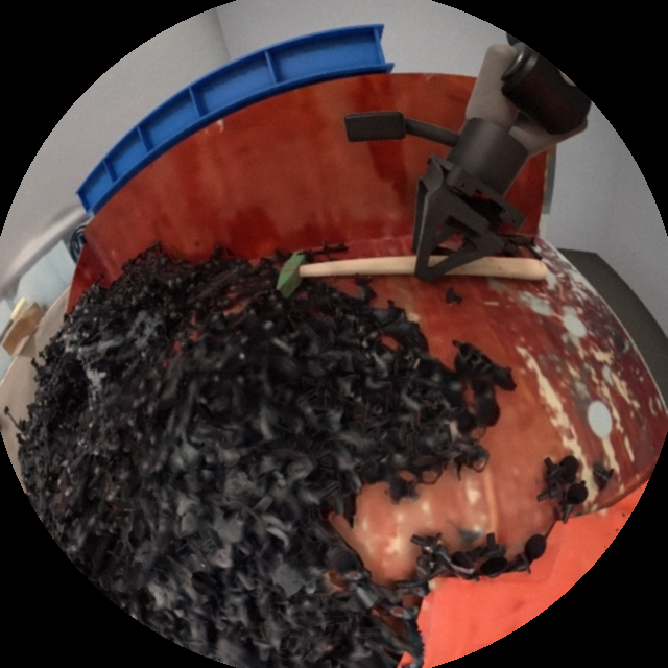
Work out how far pixel (478, 376) is from the hammer seen at (367, 265). [cm] Use a full sentence.
Pixel (478, 376) and the hammer seen at (367, 265) are 14.0 cm apart.
Who's closer to the camera, pixel (280, 394) or the hammer seen at (367, 265)? Use a full sentence.
From the camera's viewpoint, the closer of pixel (280, 394) and the hammer seen at (367, 265) is pixel (280, 394).
how far past pixel (545, 482) is pixel (478, 376), depth-wise
[cm] Use a full sentence.
Subtracting the depth of pixel (545, 482) from that of pixel (478, 376) gives 5.6 cm.
How far does the camera sit from pixel (314, 286) in cm? Use a full sentence.
The picture puts pixel (314, 286) at a depth of 23.4 cm.
Which is closer to the camera if you compare pixel (279, 429) and pixel (316, 570)? Use a full sentence.
Comparing how far pixel (279, 429) and pixel (316, 570) are from the camera, the nearer is pixel (316, 570).
